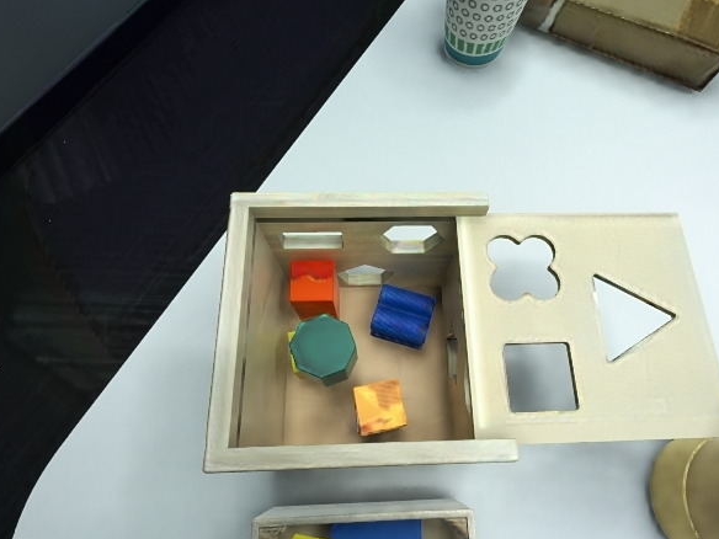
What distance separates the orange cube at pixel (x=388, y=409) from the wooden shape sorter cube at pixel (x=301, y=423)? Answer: approx. 8.4 cm
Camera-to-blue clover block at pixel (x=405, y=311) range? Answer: approx. 31.4 cm
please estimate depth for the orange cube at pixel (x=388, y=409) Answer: approx. 26.6 cm
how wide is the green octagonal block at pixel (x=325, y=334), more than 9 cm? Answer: no
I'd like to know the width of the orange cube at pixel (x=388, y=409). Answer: approx. 2.8 cm
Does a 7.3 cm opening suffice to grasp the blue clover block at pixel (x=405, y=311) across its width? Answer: yes
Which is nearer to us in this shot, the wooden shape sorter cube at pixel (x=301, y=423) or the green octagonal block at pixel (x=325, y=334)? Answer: the green octagonal block
